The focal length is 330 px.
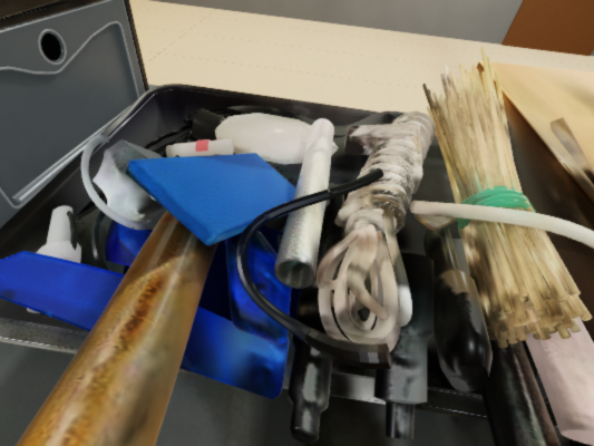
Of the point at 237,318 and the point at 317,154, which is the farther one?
the point at 317,154

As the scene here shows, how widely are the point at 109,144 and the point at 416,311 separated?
27.0cm

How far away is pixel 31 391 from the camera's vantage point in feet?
0.60

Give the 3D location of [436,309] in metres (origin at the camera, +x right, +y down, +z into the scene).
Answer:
(0.071, 0.044, 0.175)

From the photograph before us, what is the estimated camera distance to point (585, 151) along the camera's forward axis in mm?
251

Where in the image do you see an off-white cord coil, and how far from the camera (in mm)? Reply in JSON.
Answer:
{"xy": [380, 222], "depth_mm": 168}

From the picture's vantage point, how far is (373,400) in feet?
0.54

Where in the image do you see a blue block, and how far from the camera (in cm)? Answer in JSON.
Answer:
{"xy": [191, 181], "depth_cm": 16.1}

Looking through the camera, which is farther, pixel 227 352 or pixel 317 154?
pixel 317 154

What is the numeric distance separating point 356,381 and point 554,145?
0.23 m

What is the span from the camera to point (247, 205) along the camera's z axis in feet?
0.55

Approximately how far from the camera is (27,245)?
8.30 inches

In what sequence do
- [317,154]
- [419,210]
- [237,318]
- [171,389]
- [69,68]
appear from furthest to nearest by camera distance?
1. [69,68]
2. [317,154]
3. [419,210]
4. [237,318]
5. [171,389]

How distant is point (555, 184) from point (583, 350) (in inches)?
4.98

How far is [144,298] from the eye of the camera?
0.399ft

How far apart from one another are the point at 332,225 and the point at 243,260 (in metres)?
0.07

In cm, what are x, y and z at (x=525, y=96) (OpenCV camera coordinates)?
(20.7, -11.5, 31.7)

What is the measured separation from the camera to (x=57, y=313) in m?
0.16

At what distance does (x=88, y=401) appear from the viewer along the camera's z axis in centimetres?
9.0
